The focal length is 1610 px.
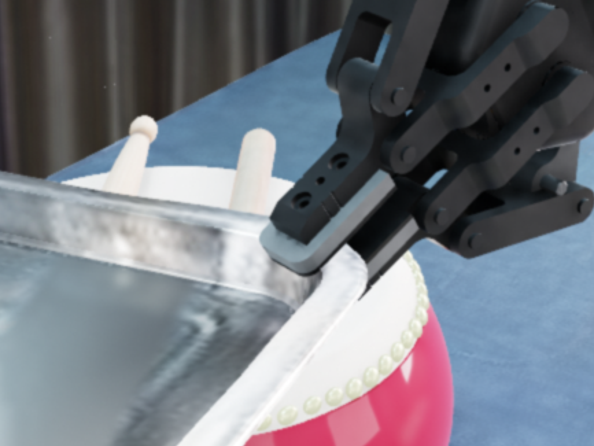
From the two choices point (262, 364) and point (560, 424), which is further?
point (560, 424)

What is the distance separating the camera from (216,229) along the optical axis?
47.3cm

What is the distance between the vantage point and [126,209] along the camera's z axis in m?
0.48

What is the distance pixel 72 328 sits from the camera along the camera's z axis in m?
0.45

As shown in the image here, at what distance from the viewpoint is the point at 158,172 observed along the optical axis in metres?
0.74

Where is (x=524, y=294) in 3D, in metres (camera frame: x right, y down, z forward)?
(0.127, 0.040, 0.901)

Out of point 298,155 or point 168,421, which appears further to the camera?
point 298,155

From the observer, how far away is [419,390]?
637 mm

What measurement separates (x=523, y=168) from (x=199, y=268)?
110mm

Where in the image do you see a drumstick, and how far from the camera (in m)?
(255, 170), 0.708 m

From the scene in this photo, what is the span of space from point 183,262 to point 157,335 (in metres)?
0.04

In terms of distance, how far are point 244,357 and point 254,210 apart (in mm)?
243

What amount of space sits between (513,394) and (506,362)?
0.096 feet

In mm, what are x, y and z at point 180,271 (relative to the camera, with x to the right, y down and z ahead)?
(-35, 14, 479)

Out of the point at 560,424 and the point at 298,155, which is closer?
the point at 560,424

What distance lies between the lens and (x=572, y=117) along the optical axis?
1.590ft

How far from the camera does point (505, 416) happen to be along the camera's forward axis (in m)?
0.79

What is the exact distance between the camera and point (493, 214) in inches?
19.28
